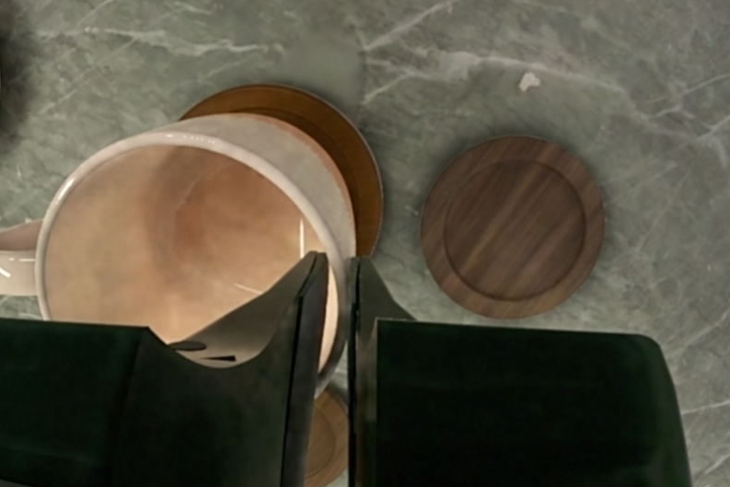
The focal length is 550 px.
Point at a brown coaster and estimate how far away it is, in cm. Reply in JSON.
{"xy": [503, 225], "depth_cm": 25.1}
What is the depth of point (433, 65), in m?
0.231
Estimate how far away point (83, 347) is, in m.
0.035
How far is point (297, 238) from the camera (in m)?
0.215
